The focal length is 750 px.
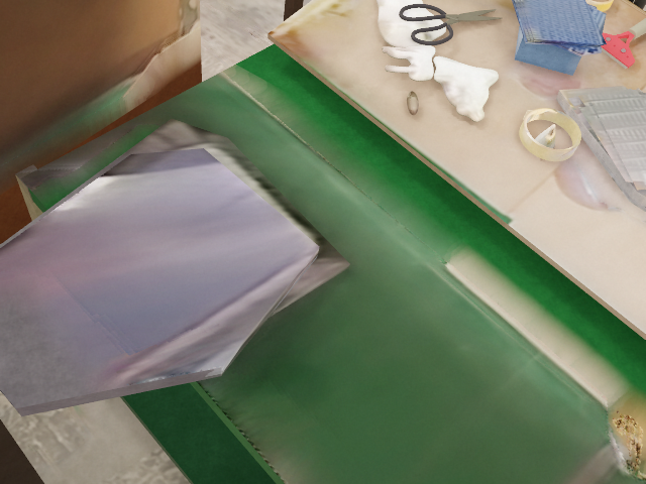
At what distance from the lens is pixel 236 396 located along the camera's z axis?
3.362ft

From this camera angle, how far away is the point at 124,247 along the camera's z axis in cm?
108.1

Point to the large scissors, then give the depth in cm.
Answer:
[465,17], 141.1 cm

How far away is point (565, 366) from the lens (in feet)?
3.638

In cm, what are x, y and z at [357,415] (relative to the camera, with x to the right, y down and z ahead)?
(4.8, 23.8, 103.0)

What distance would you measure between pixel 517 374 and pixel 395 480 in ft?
0.809

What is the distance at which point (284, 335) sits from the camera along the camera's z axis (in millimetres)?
1084

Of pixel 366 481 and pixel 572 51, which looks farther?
pixel 572 51

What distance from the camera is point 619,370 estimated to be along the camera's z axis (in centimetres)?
111.5

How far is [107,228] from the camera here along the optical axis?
1.095 meters

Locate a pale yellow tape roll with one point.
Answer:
(536, 148)

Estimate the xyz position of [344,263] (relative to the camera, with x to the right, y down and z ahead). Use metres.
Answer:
(0.033, 0.033, 1.147)

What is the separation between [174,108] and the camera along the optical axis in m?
1.297

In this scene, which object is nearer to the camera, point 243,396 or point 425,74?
point 243,396

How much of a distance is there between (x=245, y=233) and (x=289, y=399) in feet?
0.835

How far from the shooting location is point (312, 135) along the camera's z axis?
4.262 feet

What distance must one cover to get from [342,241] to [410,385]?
0.255 m

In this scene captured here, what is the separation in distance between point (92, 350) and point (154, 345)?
8.1cm

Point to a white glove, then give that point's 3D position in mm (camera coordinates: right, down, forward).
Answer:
[424, 53], at (180, -334, 1336)

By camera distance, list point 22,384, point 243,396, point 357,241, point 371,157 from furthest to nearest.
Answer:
point 371,157 → point 357,241 → point 243,396 → point 22,384
